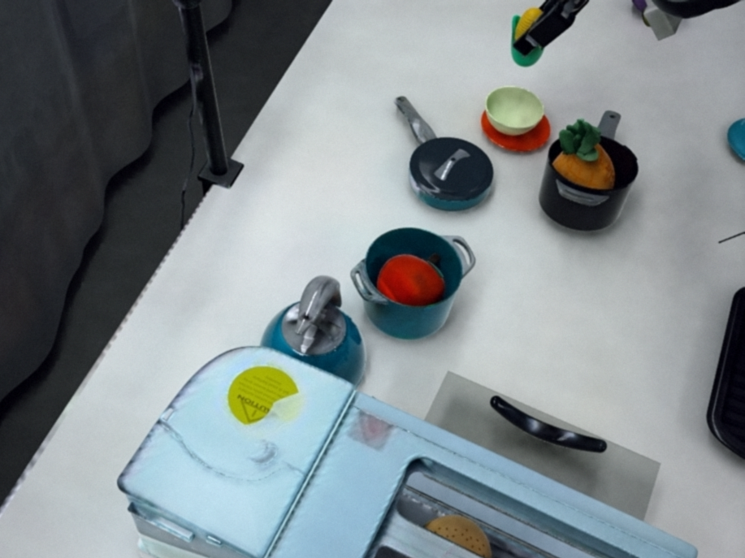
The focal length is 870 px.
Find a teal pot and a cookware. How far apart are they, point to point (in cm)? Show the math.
Teal pot: pixel (394, 244), depth ≈ 105.1 cm
Cookware: pixel (452, 175), depth ≈ 114.1 cm
Gap in the image plane ≈ 13.0 cm
Depth gap = 114.1 − 105.1 = 9.0 cm
Total distance = √(gap in the image plane² + depth gap²) = √(13.0² + 9.0²) = 15.8 cm
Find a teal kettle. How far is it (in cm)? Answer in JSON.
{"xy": [318, 291], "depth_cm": 92.0}
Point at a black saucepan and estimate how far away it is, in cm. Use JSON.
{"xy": [573, 215], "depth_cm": 110.1}
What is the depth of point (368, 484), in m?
0.725
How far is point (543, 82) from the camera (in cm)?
129.9
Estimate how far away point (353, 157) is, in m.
1.199
